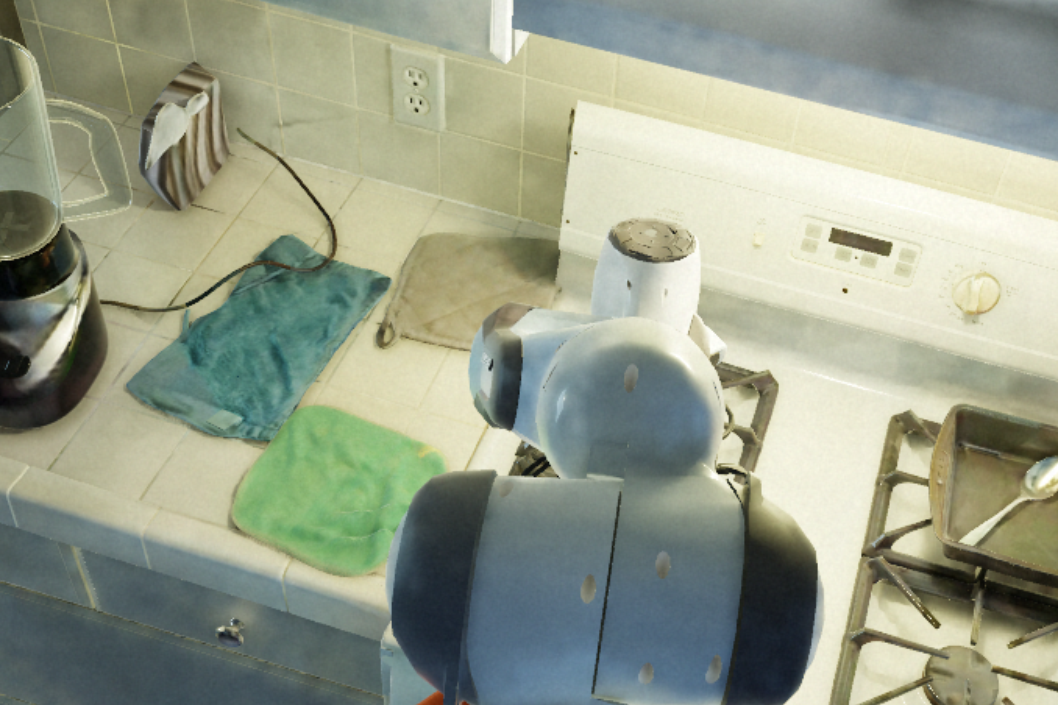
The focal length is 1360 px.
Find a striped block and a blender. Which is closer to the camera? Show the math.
Striped block: pixel (184, 166), depth ≈ 169.7 cm
Blender: pixel (24, 379), depth ≈ 144.3 cm
Comparison: 144.3 < 169.7
Closer: blender
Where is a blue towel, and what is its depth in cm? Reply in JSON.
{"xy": [261, 318], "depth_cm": 161.9}
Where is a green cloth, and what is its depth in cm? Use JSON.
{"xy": [333, 485], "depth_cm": 147.4}
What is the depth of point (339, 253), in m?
1.717
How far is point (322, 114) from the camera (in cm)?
175.8
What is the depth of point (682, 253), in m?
1.055
